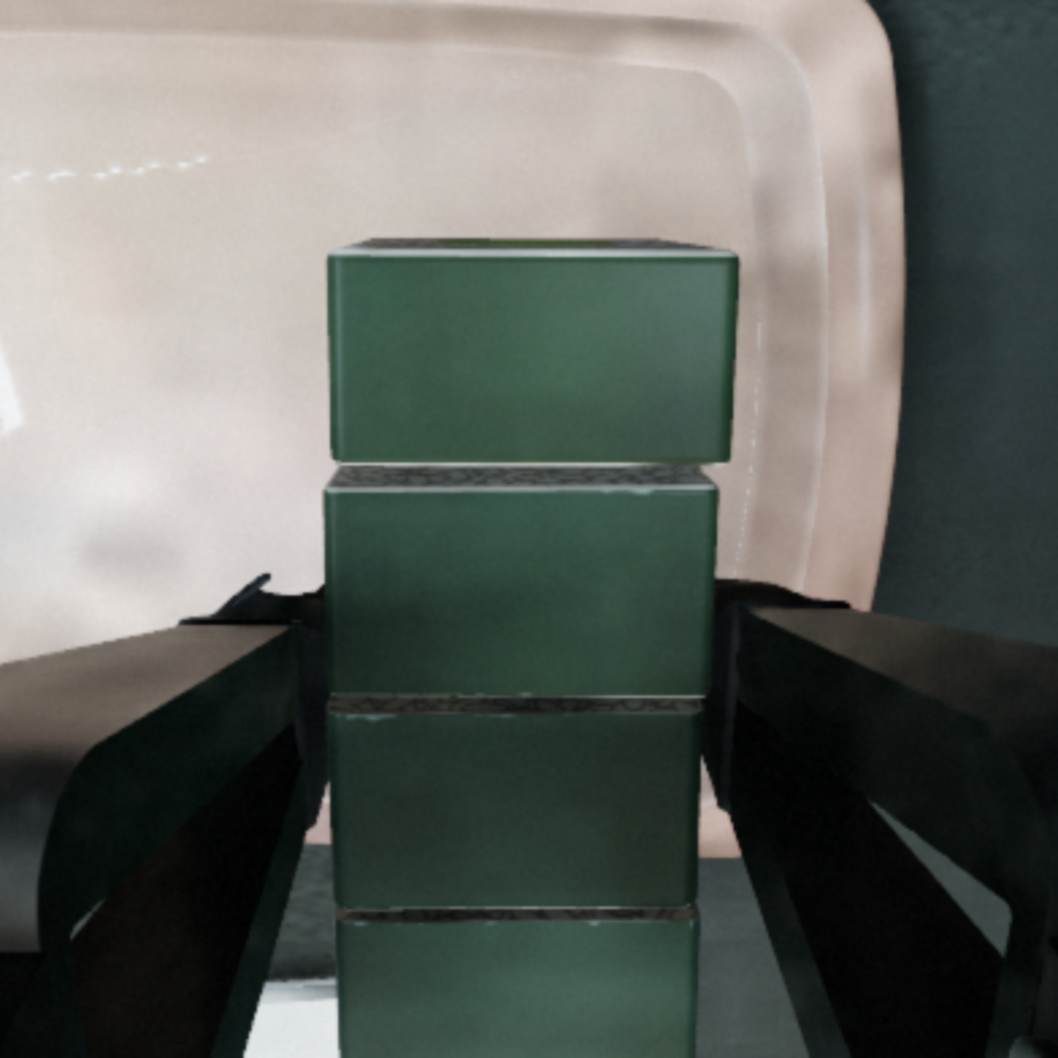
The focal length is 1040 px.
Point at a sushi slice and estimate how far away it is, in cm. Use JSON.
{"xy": [496, 1021], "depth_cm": 10.6}
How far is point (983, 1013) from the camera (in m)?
0.082
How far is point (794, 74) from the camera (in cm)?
16.1
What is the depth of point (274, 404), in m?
0.181
